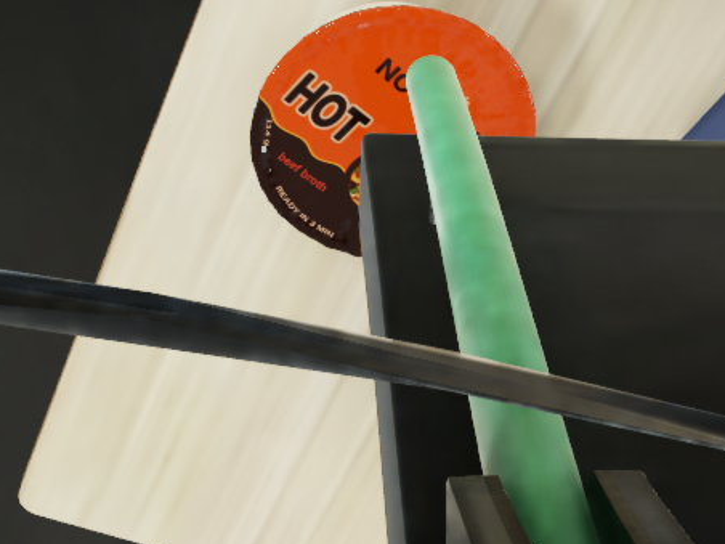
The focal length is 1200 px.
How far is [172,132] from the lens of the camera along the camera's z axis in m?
0.69

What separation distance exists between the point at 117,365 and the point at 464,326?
592 millimetres

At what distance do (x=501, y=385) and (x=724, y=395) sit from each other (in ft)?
0.58

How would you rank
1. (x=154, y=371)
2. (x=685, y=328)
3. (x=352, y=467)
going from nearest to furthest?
1. (x=685, y=328)
2. (x=154, y=371)
3. (x=352, y=467)

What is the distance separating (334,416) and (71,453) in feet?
0.59

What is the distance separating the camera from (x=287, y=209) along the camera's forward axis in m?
0.63

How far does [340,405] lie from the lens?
0.80 meters

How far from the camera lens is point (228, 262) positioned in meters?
0.73

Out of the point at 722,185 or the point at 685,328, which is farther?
the point at 722,185

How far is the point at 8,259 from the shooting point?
64.11 inches

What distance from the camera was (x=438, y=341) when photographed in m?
0.25

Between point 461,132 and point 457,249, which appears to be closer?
point 457,249

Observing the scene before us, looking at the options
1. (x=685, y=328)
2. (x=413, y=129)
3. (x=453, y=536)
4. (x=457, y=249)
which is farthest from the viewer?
(x=413, y=129)

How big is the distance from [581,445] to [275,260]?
52.3 cm

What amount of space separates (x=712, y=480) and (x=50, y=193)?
1454 mm

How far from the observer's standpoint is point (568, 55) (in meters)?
0.68

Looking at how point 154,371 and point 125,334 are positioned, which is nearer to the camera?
point 125,334

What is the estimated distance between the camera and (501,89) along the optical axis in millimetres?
600

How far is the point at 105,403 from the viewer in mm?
783

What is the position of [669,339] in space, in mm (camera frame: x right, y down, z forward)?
(65, 14, 256)

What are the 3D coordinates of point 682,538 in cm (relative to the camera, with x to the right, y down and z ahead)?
(3.8, 3.2, 14.4)

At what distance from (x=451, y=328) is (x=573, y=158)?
104 mm

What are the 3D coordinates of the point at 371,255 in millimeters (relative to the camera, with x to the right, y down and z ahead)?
(2, -4, 305)
